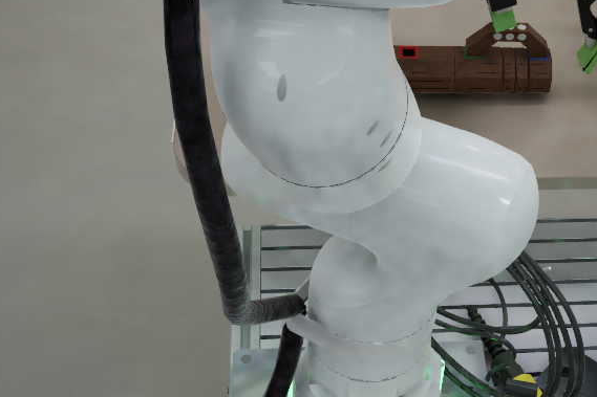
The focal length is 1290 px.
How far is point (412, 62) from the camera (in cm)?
137.3
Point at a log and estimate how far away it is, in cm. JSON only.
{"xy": [518, 72], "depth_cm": 138.9}
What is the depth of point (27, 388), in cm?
215.8
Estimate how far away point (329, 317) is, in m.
1.068
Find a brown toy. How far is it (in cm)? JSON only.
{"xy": [478, 38], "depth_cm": 137.1}
